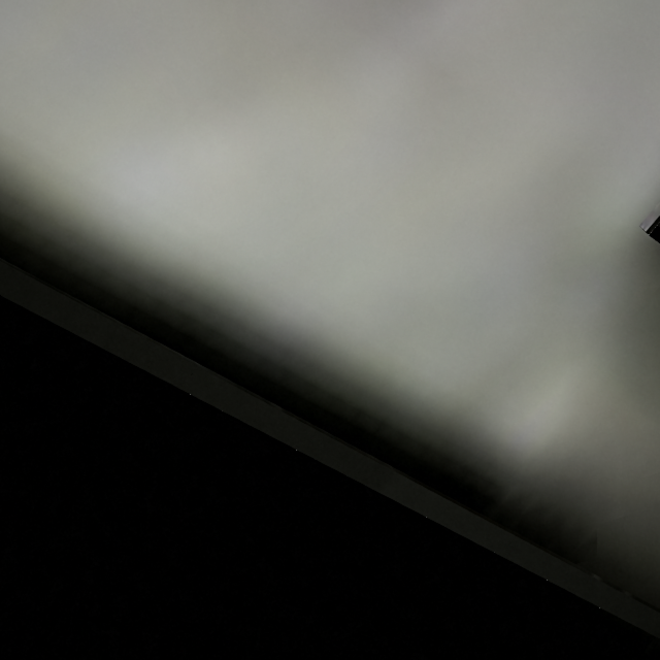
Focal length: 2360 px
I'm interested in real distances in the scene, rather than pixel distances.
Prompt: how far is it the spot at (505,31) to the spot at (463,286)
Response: 0.37 m

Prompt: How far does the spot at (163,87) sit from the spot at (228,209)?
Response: 0.20 m

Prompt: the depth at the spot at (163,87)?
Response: 2.70 m

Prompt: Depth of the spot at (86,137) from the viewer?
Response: 2.70 m

